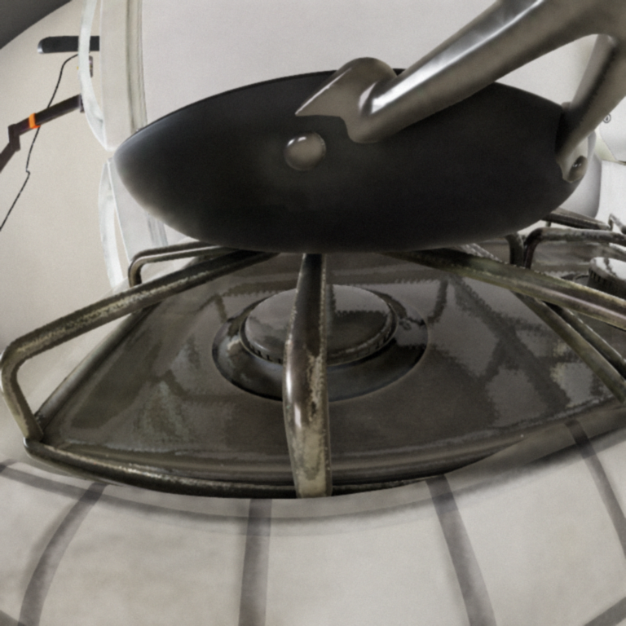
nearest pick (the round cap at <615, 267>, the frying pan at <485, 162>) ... the frying pan
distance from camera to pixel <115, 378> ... 0.118 m
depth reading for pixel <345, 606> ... 0.034 m
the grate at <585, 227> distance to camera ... 0.156 m
